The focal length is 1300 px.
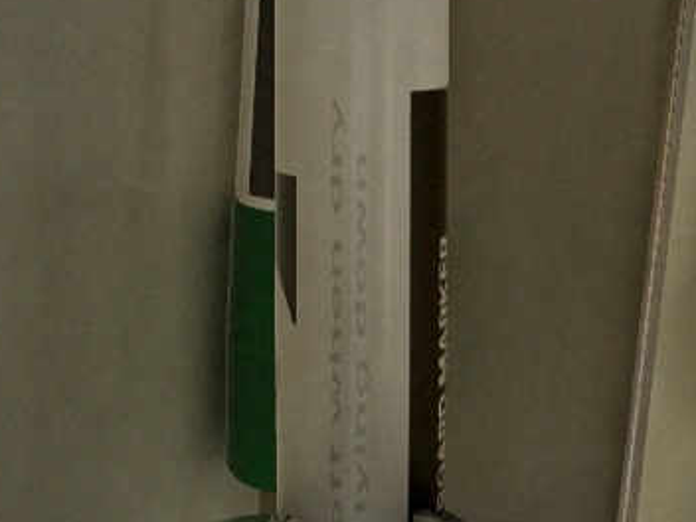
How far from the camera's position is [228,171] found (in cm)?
17.7

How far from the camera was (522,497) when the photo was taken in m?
0.177

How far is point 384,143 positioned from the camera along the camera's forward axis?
0.118 meters

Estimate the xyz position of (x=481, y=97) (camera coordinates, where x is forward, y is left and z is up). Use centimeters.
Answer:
(17.0, -1.7, 2.1)

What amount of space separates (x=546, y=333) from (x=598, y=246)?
1.4cm

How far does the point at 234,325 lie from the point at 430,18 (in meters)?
0.067

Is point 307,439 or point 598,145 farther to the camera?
point 598,145

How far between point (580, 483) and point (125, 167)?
0.072 meters

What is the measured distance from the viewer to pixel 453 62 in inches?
6.75

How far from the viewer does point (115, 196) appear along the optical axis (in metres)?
0.156

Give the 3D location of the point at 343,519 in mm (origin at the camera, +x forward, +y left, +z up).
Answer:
(125, 0, -25)

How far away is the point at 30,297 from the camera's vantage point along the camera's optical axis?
0.145m

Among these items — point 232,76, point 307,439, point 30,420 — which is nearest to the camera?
point 307,439

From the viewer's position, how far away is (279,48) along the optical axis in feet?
0.398

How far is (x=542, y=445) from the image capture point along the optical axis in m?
0.174

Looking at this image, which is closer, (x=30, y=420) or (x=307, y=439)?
(x=307, y=439)

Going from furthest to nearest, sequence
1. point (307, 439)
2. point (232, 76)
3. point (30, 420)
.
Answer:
point (232, 76)
point (30, 420)
point (307, 439)

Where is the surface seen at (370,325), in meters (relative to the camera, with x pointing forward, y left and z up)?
(0.121, -0.002, -0.006)

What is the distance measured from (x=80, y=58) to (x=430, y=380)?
0.182 feet

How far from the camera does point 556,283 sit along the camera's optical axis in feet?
0.556

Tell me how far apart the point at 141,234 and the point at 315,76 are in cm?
5.1
